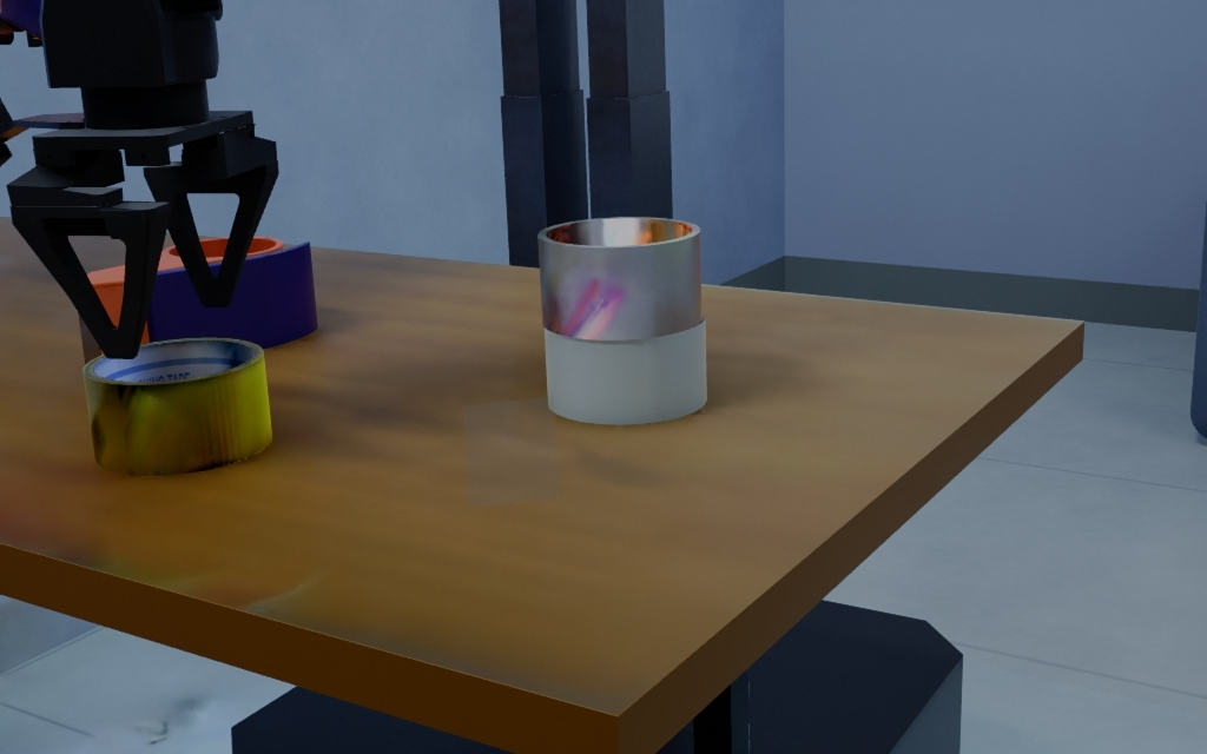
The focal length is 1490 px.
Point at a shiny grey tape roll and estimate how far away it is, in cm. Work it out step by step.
Pixel: (611, 280)
Endpoints: (540, 282), (701, 274)
Size in pixels = √((701 − 540)² + (282 − 274)²) = 161 px
True size ≈ 8.2 cm
Distance from the camera = focal length × true size / size in pixels = 1490 × 8.2 / 161 = 75.9 cm
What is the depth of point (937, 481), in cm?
71.7
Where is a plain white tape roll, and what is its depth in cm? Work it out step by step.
Pixel: (670, 384)
Endpoints: (547, 381), (705, 364)
Size in pixels = √((705 − 547)² + (381 − 364)²) = 159 px
True size ≈ 8.3 cm
Distance from the camera = focal length × true size / size in pixels = 1490 × 8.3 / 159 = 77.8 cm
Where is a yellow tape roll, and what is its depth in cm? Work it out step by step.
Pixel: (185, 423)
Endpoints: (89, 416), (268, 396)
Size in pixels = √((268 − 89)² + (416 − 396)²) = 180 px
True size ≈ 8.5 cm
Distance from the camera = focal length × true size / size in pixels = 1490 × 8.5 / 180 = 70.4 cm
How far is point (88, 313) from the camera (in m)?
0.673
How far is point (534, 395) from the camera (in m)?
0.815
